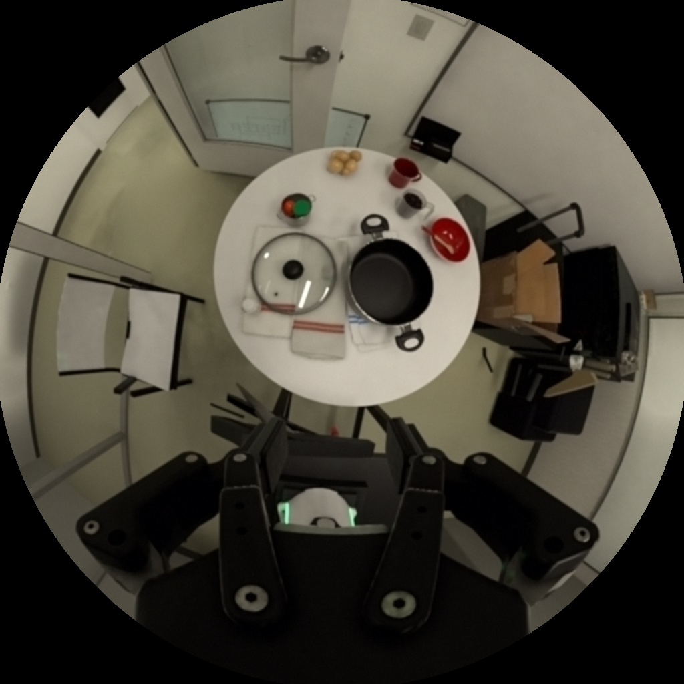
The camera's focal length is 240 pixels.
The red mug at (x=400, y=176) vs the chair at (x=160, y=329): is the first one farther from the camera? No.
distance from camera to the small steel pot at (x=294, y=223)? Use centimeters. ~63.0 cm.
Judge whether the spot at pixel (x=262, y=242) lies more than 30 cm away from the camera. Yes.
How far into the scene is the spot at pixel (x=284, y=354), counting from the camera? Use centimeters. ~67.5 cm.
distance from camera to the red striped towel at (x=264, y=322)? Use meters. ~0.656 m.
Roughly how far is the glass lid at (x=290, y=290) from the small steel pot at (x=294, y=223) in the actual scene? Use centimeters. ~20.3 cm.
